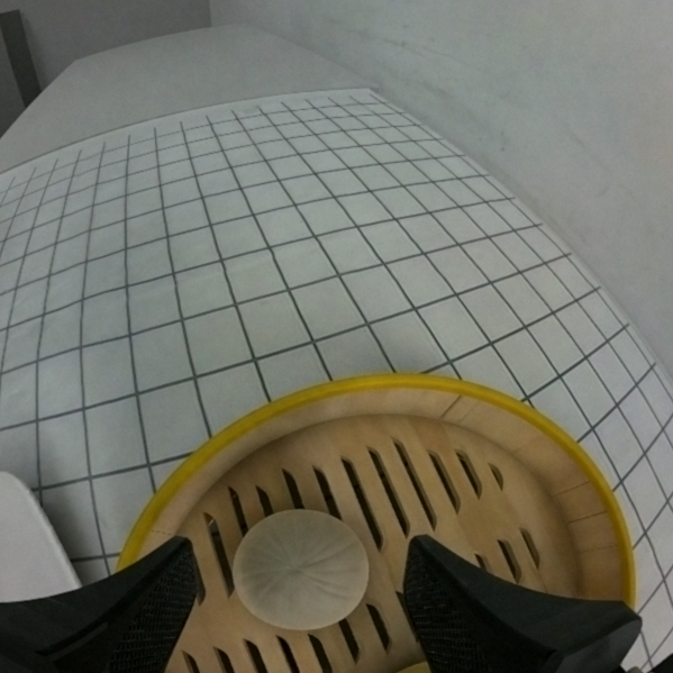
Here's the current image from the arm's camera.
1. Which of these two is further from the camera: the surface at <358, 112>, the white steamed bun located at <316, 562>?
Farther: the surface at <358, 112>
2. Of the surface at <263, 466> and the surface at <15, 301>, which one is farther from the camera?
Looks like the surface at <15, 301>.
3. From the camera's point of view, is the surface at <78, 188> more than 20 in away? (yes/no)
no
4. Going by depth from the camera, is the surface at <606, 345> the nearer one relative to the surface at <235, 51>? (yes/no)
yes
